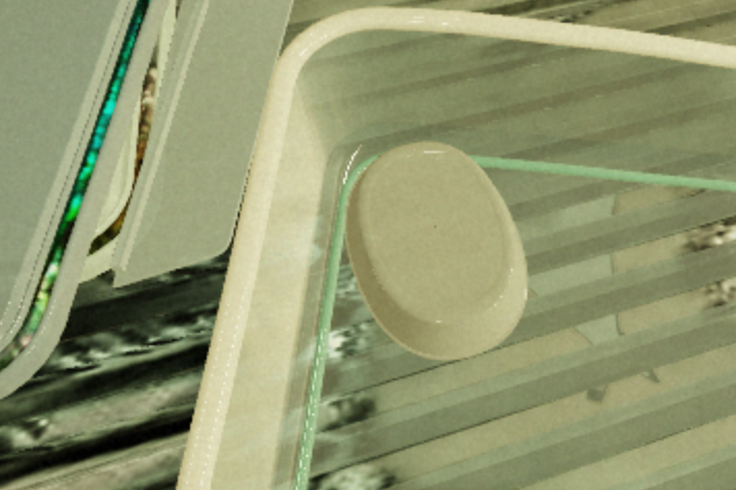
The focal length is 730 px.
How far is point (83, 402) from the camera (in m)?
0.203
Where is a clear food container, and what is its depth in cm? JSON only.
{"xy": [265, 381], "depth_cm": 18.3}
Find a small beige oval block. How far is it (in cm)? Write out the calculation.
Pixel: (402, 276)
Edges: (400, 146), (470, 357)
Size in the image = √((470 - 400)² + (357 - 146)²) = 222 px
Physical size ≈ 6.7 cm
Distance = focal length · physical size / size in the image = 730 · 6.7 / 222 = 22.0 cm
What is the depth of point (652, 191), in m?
0.245
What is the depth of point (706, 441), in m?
0.208
